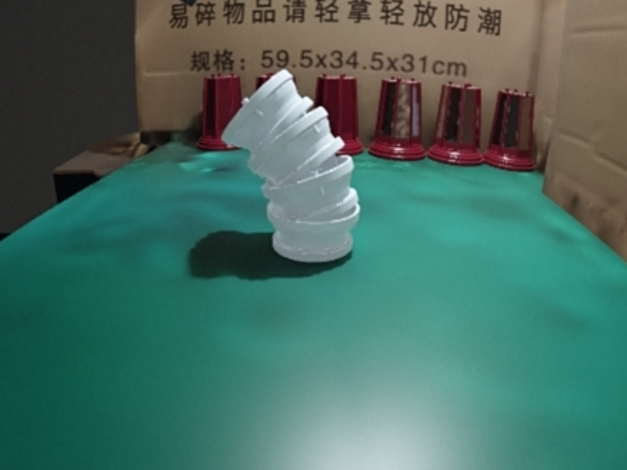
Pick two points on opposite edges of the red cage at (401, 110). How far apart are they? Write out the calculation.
True span ≈ 10.0 cm
Opposite edges: (395, 161), (406, 81)
Apparent span = sqrt((406 - 395)^2 + (161 - 81)^2) = 81 px
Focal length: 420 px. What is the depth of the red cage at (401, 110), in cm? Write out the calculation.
Depth = focal length * true span / apparent span = 420 * 10.0 / 81 = 51.9 cm
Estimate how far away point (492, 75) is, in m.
0.507
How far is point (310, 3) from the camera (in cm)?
50.9
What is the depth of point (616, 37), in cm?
26.2
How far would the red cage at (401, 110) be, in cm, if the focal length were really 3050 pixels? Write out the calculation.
Depth = focal length * true span / apparent span = 3050 * 10.0 / 81 = 376.5 cm
